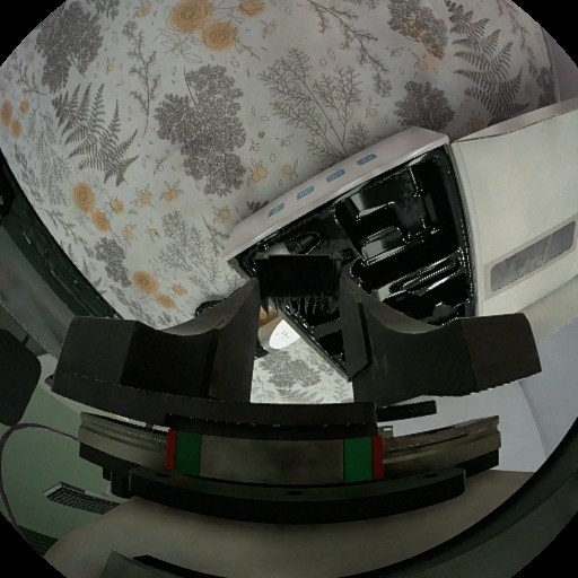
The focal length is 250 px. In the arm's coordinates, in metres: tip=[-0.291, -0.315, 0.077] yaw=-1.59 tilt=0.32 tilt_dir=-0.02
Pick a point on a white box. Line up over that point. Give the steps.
White box: at (537, 168)
Spot straight below the gripper: (298, 224)
Offset right in the picture ≈ 0.220 m
Offset up in the picture ≈ 0.079 m
Picture right, in the arm's axes = (cos(yaw), sin(yaw)) = (cos(-1.59), sin(-1.59)) = (-0.019, -1.000)
Picture up, in the arm's axes = (-sin(yaw), cos(yaw)) = (1.000, -0.019)
Move = offset right × picture right + offset up × picture up = 0.220 × (-0.019, -1.000) + 0.079 × (1.000, -0.019) = (0.075, -0.222) m
Goal = tip + move = (-0.291, -0.315) + (0.075, -0.222) = (-0.216, -0.537) m
Length of the move = √(0.075² + (-0.222)²) = 0.234 m
Lined up already (within 0.02 m)? 0.234 ≥ 0.02, so no
